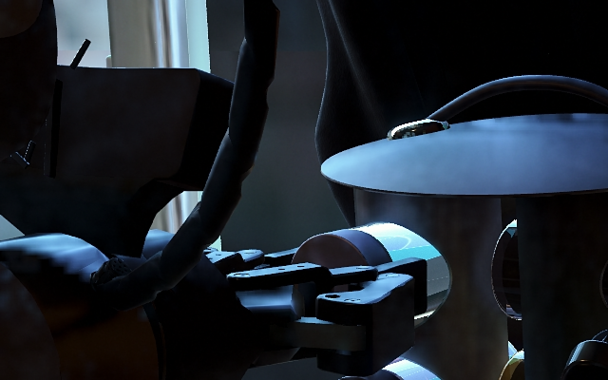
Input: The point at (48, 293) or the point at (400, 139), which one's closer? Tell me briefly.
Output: It's the point at (48, 293).
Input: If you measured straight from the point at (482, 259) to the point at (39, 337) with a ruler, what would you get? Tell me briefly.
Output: Approximately 268 millimetres.
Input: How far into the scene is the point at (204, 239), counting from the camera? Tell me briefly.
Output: Roughly 736 millimetres from the viewpoint.
